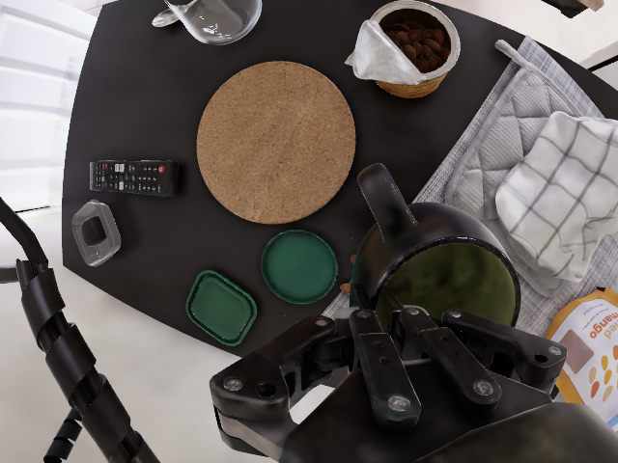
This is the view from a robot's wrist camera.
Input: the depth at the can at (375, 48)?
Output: 20.9 centimeters.
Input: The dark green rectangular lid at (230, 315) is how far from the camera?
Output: 36.1 centimeters.
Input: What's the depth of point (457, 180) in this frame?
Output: 27.2 centimeters.
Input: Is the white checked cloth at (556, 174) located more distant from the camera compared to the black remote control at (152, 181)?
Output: No.
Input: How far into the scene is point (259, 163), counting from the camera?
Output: 31.0 centimeters.
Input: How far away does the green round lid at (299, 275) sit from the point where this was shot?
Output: 33.2 centimeters.
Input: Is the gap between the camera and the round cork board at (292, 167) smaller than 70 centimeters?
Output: Yes.
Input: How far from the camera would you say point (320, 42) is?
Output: 28.2 centimeters.
